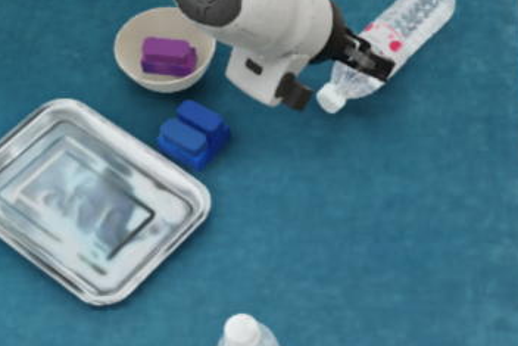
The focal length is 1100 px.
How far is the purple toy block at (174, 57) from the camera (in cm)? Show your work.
True span: about 6.4 cm
Edges: (142, 54), (196, 60)
Apparent span = sqrt((196 - 142)^2 + (60 - 54)^2) = 54 px
Depth = focal length * true span / apparent span = 1100 * 6.4 / 54 = 130.4 cm
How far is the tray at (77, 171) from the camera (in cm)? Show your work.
True span: about 19.2 cm
Edges: (32, 262), (129, 134)
Apparent span = sqrt((129 - 32)^2 + (262 - 134)^2) = 161 px
Depth = focal length * true span / apparent span = 1100 * 19.2 / 161 = 131.2 cm
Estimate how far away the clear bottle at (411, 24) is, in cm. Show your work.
True span: about 6.1 cm
Edges: (391, 4), (426, 40)
Apparent span = sqrt((426 - 391)^2 + (40 - 4)^2) = 50 px
Depth = focal length * true span / apparent span = 1100 * 6.1 / 50 = 134.2 cm
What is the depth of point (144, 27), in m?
1.338
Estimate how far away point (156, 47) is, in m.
1.303
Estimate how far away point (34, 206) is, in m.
1.246
